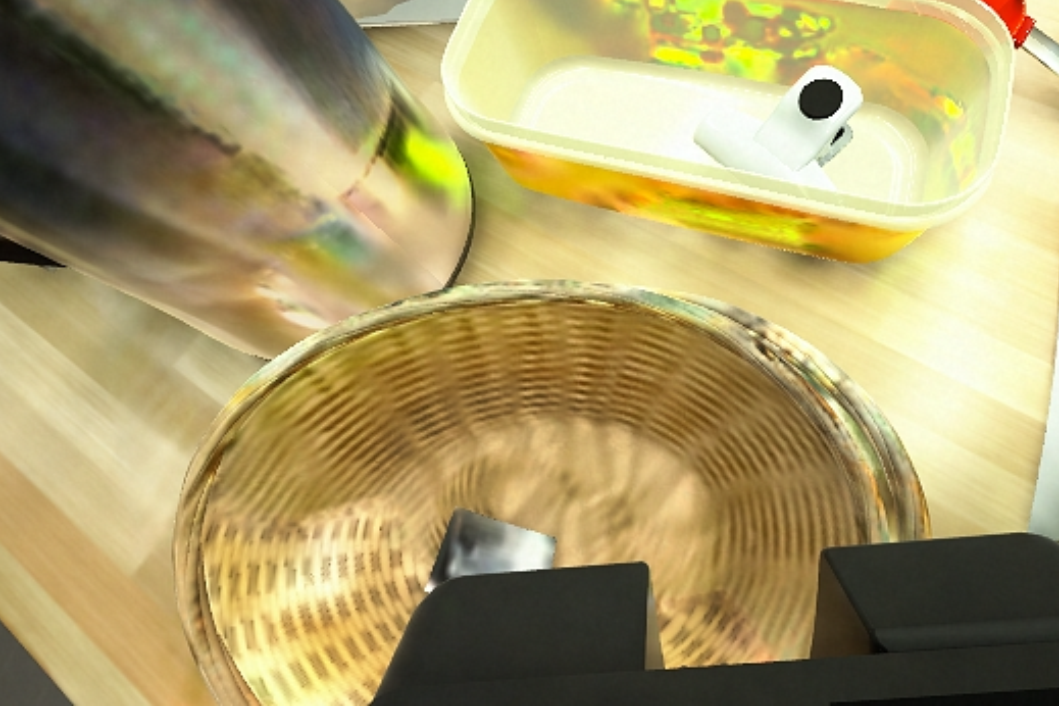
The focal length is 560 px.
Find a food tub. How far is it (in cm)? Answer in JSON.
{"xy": [523, 62], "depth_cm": 31.1}
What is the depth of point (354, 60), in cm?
20.2
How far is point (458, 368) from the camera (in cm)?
20.6
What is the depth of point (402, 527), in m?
0.212
